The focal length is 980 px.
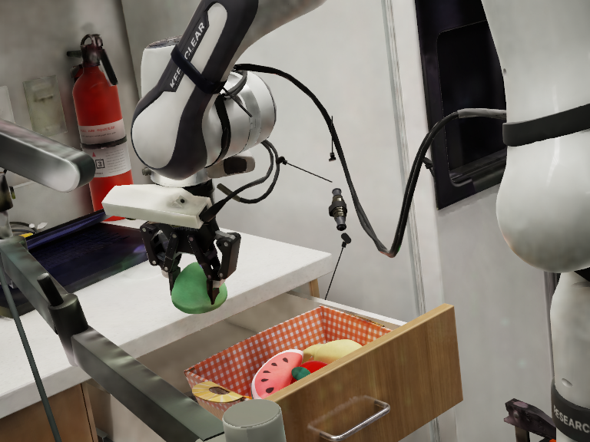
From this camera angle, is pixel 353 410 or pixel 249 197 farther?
pixel 249 197

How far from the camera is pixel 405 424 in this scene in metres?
1.359

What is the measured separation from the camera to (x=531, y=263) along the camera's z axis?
78.8 centimetres

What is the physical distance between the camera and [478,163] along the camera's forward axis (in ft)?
5.168

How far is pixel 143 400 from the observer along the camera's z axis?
0.572 m

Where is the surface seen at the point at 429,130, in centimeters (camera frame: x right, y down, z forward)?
(19.8, -13.5, 145.2)

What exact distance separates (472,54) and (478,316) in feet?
1.382

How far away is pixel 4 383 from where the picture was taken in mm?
1252

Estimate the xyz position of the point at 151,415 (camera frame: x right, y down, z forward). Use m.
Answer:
(-0.082, 0.112, 0.565)

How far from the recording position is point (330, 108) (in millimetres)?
1585

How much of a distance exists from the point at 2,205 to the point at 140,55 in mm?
1163

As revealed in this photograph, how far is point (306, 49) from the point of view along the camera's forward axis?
158.6 centimetres

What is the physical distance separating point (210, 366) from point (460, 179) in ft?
1.585

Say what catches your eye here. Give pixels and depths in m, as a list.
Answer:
- green pear plush toy (190, 279): 1.306 m
- fire extinguisher (110, 146): 1.870 m

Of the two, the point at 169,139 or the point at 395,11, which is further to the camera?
the point at 395,11

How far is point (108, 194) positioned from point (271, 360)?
35.2cm

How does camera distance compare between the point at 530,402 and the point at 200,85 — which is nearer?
the point at 200,85

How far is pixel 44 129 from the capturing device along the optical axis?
1.893 meters
